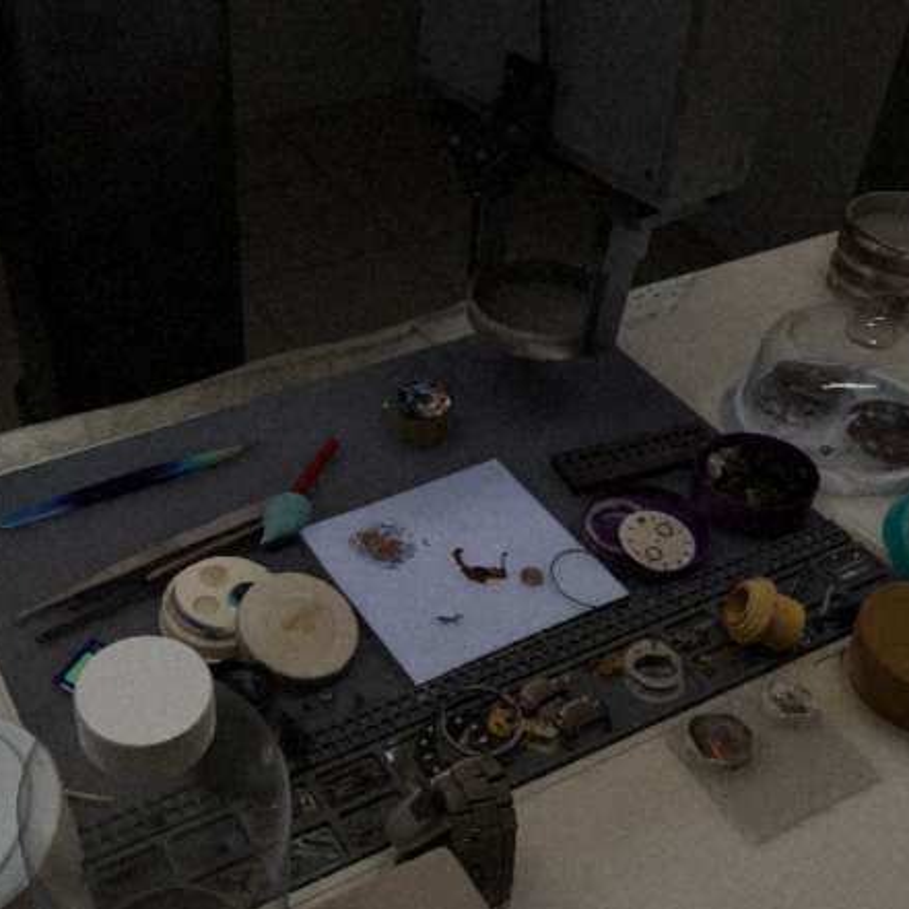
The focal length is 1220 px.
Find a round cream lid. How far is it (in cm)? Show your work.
Position in the image: (287, 644)
Edge pixels: (246, 591), (346, 663)
Size in pixels = √((346 - 246)² + (663 - 591)²) = 123 px
Actual size ≈ 4.6 cm
Distance = focal length · actual size / size in pixels = 1220 · 4.6 / 123 = 45.6 cm
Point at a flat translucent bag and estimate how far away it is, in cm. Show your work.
Position in the image: (831, 755)
Edge pixels: (723, 696), (820, 807)
Size in pixels = √((820 - 723)² + (807 - 696)²) = 147 px
Actual size ≈ 5.2 cm
Distance = focal length · actual size / size in pixels = 1220 · 5.2 / 147 = 43.2 cm
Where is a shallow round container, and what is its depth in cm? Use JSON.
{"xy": [508, 291], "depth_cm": 57.0}
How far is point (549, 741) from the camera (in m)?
0.428
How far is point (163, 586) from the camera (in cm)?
48.3
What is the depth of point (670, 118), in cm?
41.8
